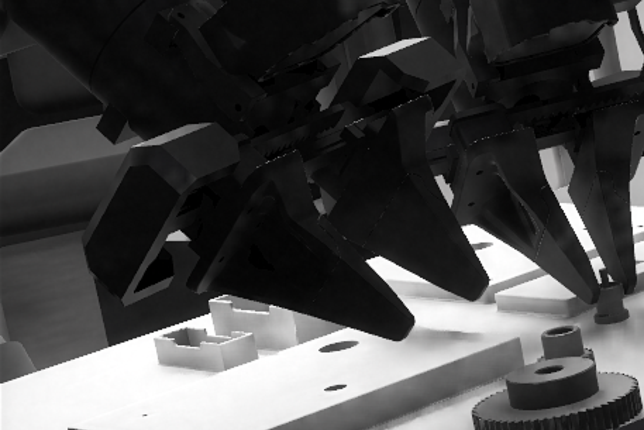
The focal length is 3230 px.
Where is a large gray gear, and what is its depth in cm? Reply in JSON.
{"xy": [581, 403], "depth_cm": 117.3}
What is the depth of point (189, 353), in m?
1.402
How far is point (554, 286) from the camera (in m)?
1.387
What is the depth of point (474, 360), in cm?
126.8
